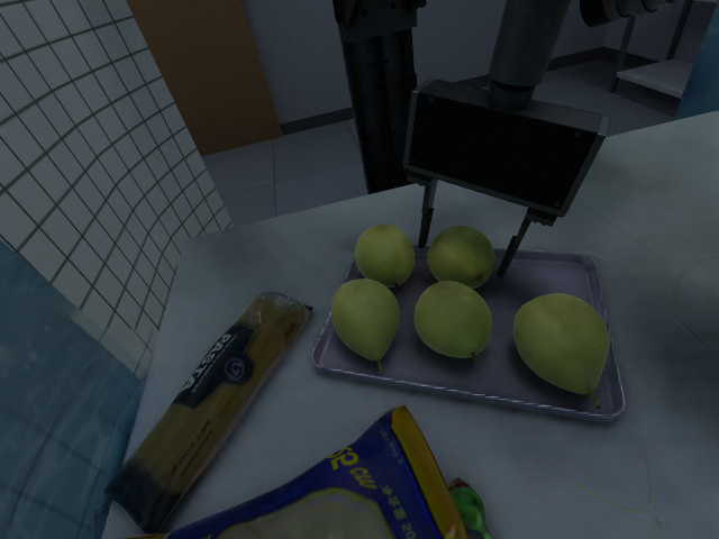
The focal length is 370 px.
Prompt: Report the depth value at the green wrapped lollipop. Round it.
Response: ~28 centimeters.

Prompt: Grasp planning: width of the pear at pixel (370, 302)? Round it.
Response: ~7 centimeters.

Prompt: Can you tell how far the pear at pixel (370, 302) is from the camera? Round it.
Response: ~38 centimeters.

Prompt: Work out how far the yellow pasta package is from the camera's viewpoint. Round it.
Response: ~34 centimeters.

